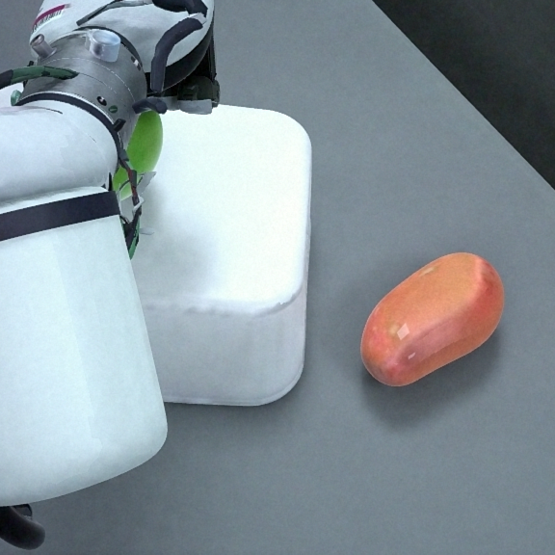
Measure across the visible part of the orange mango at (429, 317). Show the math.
Physical size ≈ 6.6 cm
Endpoints: (404, 280), (457, 359)
Size in the image = √((457 - 404)² + (359 - 280)²) = 95 px
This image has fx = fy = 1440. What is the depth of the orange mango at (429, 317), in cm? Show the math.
Distance from the camera = focal length · physical size / size in the image = 1440 · 6.6 / 95 = 100.0 cm
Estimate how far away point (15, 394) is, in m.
0.379
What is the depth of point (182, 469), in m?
0.937
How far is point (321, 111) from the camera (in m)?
1.154
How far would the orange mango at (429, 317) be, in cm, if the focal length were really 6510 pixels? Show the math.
Distance from the camera = focal length · physical size / size in the image = 6510 · 6.6 / 95 = 452.3 cm
